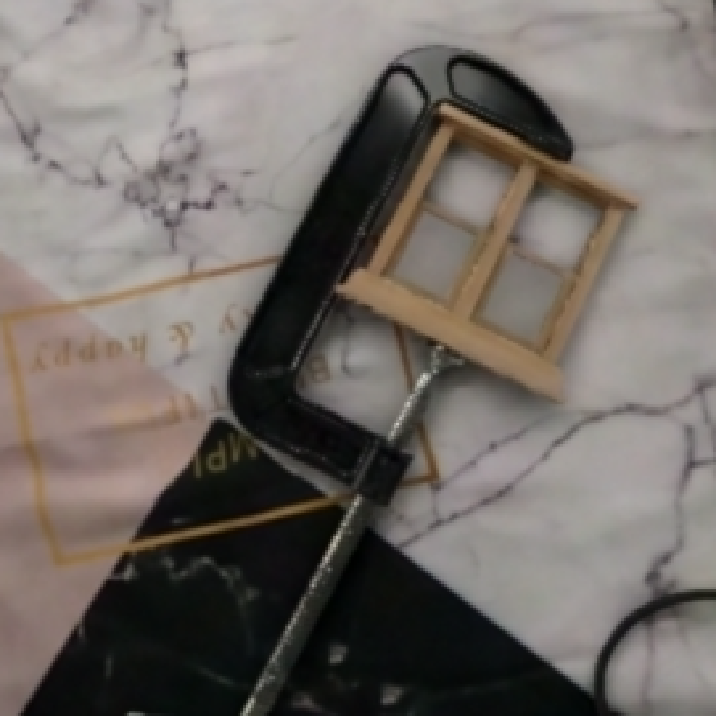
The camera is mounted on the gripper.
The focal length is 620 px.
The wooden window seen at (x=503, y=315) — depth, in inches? Approx. 16.3 inches
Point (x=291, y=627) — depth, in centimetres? Approx. 39.7 centimetres
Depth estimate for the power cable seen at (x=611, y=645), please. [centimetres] Approx. 42.1 centimetres
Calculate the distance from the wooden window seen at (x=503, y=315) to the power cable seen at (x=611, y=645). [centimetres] Approx. 22.2 centimetres
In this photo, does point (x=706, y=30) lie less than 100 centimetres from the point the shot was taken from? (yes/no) Yes
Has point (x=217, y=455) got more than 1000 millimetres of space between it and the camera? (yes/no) No
